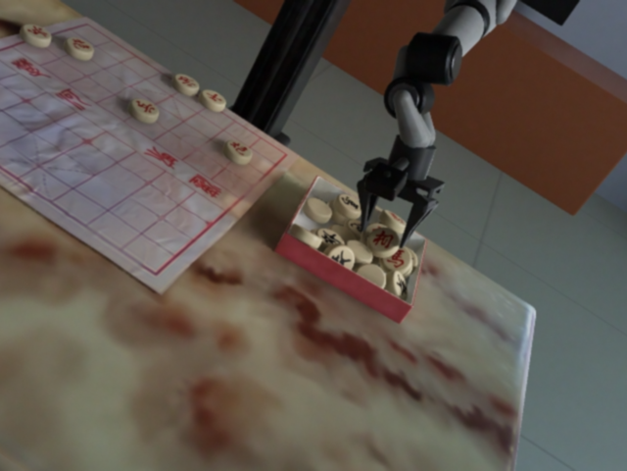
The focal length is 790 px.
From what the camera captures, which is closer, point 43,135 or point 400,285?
point 43,135

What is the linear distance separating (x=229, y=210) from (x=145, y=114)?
204 mm

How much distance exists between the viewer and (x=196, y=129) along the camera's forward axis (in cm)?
122.0

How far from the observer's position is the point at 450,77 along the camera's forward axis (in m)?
1.027

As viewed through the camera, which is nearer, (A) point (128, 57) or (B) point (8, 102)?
(B) point (8, 102)

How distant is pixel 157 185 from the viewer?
3.443 feet

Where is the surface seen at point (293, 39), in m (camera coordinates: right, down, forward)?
(-0.041, -0.399, 1.604)

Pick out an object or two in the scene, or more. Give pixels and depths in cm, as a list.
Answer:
- chess board sheet (156, 221): 98.8 cm
- red box (380, 305): 106.9 cm

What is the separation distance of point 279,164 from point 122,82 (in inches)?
10.89

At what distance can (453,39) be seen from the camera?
101.1 centimetres

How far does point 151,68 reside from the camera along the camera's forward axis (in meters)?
1.307

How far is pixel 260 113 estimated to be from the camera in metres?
1.702

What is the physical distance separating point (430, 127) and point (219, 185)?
308mm

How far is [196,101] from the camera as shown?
4.236 ft

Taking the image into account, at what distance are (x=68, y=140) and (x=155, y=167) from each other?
0.121 meters

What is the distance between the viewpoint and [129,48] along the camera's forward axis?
1325mm

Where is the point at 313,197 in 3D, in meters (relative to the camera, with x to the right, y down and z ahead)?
(-0.001, -0.057, 1.196)

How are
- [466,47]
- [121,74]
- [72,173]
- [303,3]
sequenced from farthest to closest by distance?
[303,3] > [121,74] > [466,47] > [72,173]
